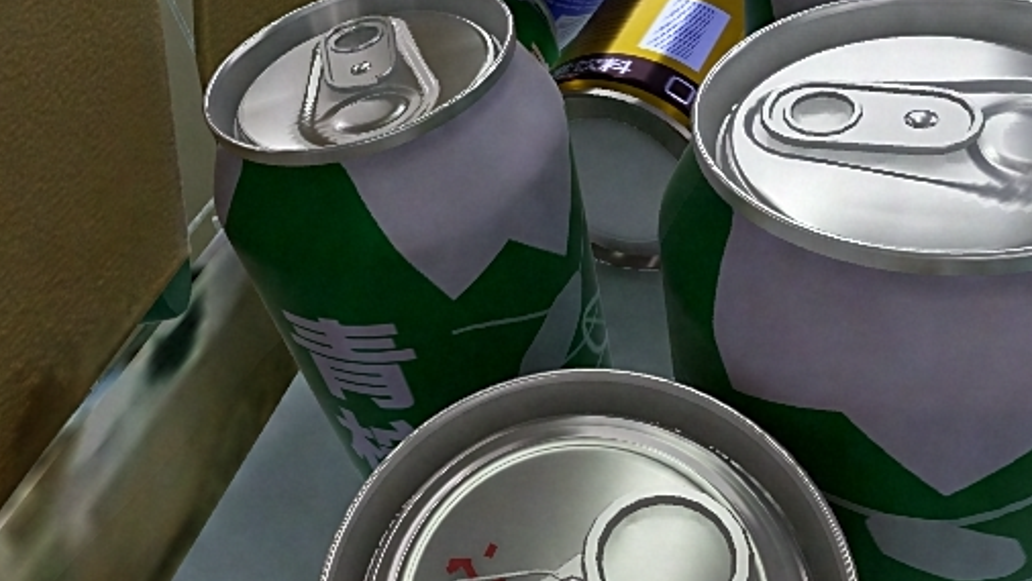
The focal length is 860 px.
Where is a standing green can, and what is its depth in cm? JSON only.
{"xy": [339, 151], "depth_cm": 12.4}
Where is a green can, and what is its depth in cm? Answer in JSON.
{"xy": [957, 398], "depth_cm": 9.0}
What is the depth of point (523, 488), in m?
0.107
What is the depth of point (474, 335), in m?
0.144
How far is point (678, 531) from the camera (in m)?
0.099
